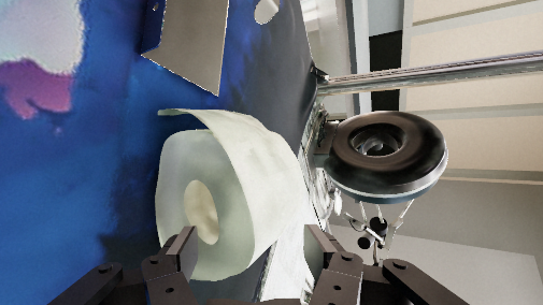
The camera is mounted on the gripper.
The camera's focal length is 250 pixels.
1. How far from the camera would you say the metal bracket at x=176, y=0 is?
211 millimetres.
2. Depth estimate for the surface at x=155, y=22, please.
174 millimetres.
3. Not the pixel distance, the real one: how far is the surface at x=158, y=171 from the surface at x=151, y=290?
139 millimetres.
